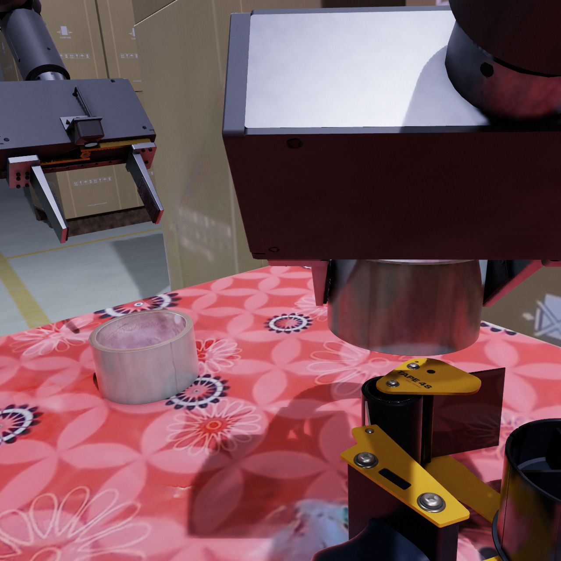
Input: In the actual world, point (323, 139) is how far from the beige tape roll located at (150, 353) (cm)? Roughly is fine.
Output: 30
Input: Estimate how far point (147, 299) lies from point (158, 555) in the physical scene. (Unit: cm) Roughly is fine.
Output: 41
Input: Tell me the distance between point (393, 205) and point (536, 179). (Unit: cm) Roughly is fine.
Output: 4
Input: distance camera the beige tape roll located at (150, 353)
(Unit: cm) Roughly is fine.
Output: 40
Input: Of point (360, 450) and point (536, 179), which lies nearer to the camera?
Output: point (536, 179)
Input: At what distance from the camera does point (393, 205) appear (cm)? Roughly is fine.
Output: 16
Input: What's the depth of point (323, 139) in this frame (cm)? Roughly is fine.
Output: 13
